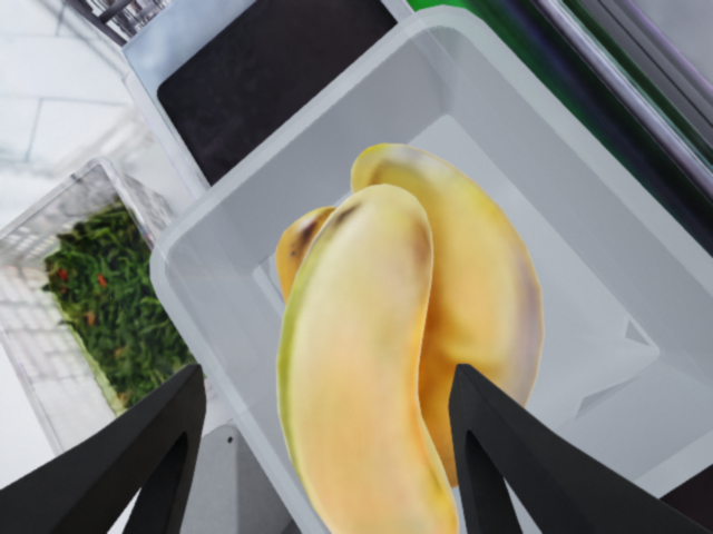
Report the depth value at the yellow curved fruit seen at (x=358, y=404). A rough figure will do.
~6 inches
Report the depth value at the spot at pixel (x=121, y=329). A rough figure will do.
~47 inches
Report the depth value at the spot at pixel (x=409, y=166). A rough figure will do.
~8 inches
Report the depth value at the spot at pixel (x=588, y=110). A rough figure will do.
~8 inches
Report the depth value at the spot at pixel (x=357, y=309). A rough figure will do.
~6 inches
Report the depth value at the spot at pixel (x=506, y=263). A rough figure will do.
~7 inches
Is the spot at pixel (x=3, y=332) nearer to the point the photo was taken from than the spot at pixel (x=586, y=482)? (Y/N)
N
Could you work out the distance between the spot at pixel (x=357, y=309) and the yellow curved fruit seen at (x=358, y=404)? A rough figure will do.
~1 inch
